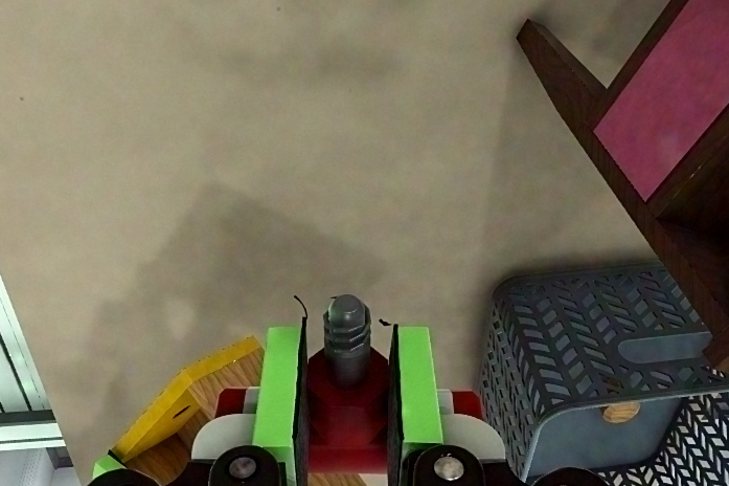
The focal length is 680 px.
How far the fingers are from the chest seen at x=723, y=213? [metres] Approximately 0.175m.
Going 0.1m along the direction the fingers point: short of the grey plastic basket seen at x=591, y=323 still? Yes.
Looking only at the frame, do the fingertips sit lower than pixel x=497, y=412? No.
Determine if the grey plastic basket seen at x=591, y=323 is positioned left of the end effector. No.
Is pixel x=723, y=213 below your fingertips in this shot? No.
